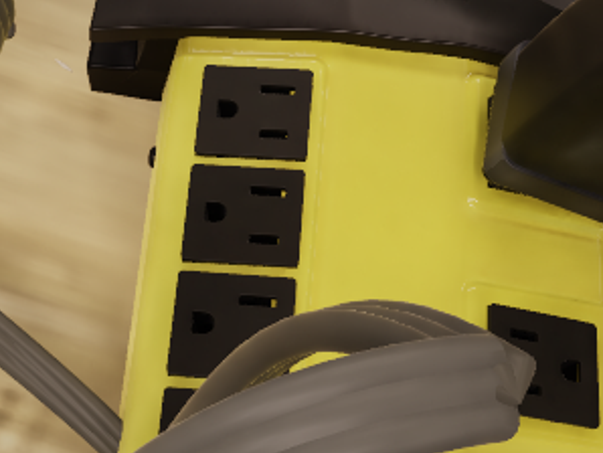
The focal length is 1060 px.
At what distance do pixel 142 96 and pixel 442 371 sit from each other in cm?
23.0

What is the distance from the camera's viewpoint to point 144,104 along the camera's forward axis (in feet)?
1.020

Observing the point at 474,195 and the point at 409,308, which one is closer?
the point at 409,308

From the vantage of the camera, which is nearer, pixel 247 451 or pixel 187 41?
pixel 247 451

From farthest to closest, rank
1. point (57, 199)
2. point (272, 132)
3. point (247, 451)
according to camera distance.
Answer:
point (57, 199) → point (272, 132) → point (247, 451)

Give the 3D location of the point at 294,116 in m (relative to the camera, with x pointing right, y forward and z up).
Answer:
(-0.002, 0.265, 0.027)

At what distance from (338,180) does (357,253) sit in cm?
1.9

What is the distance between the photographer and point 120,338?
281 mm

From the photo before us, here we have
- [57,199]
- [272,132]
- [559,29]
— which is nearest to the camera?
[559,29]

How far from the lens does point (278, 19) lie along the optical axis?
0.276 meters

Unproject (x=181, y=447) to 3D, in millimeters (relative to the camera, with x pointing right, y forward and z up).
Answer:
(-11, 92, -19)

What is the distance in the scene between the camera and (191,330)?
0.242 metres

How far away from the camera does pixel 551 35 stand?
0.247 metres

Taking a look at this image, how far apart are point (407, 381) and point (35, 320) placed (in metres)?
0.205

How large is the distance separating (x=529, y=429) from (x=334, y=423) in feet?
0.552

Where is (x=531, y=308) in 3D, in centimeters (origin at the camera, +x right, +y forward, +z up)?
(5.4, 25.9, -2.0)

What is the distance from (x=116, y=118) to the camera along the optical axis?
307mm

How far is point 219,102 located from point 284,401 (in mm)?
186

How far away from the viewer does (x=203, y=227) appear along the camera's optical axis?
0.827 feet

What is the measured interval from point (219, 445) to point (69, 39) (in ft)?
0.807

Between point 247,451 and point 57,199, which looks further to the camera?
point 57,199

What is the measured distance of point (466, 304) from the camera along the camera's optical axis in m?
0.254

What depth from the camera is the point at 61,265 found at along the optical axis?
0.287 metres
